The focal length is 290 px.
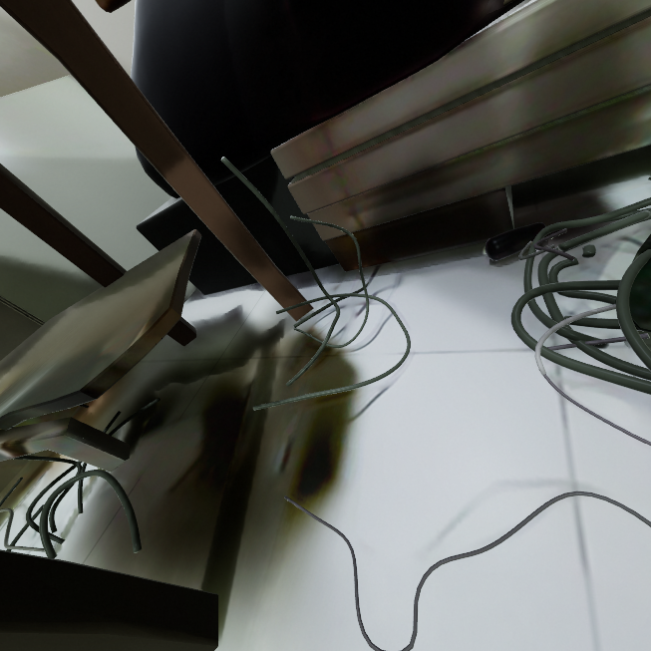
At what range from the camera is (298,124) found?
1.183 feet

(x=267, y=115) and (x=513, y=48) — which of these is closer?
(x=513, y=48)

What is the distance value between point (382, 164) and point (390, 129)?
0.128 ft

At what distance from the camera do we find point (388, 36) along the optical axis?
283mm

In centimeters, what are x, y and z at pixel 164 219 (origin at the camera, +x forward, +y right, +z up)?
(63.4, -32.7, 21.8)

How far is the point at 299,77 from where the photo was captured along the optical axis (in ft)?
1.11

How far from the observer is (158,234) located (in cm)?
68.0

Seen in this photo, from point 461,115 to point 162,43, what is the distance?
1.423 ft

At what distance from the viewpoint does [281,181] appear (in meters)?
0.47

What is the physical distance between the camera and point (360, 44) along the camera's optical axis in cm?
29.7

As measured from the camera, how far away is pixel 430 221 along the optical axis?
15.83 inches

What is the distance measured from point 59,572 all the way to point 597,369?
379 millimetres

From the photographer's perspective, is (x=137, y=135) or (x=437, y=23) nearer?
(x=437, y=23)

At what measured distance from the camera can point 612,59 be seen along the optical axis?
0.769 feet

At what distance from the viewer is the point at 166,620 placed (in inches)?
8.09

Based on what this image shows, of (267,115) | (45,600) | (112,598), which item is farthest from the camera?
(267,115)

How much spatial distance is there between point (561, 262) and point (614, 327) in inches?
3.63

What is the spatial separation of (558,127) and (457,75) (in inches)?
4.40

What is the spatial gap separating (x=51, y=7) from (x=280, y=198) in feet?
0.92

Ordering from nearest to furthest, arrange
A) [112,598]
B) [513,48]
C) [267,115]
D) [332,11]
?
1. [112,598]
2. [513,48]
3. [332,11]
4. [267,115]

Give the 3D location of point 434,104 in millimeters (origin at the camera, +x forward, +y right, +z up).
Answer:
(299, 113, 225)

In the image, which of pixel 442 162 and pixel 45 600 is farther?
pixel 442 162

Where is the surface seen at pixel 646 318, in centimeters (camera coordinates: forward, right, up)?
(19.6, 23.4, 0.5)
